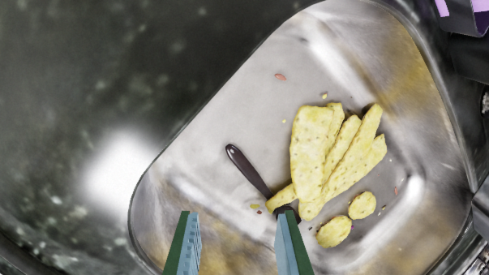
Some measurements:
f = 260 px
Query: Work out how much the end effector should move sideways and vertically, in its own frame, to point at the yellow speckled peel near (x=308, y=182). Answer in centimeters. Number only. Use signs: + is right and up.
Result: [11.2, -14.5]
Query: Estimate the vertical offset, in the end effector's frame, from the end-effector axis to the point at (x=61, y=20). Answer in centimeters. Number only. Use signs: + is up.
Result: 9.7
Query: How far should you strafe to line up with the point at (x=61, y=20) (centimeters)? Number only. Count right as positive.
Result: -10.8
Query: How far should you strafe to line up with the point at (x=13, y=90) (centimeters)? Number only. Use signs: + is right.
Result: -15.2
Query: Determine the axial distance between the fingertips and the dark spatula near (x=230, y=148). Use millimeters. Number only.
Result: 229
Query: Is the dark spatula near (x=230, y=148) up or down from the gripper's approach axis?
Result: down
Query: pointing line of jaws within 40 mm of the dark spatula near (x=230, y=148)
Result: no
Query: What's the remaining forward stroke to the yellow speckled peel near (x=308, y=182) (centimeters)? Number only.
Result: 22.8
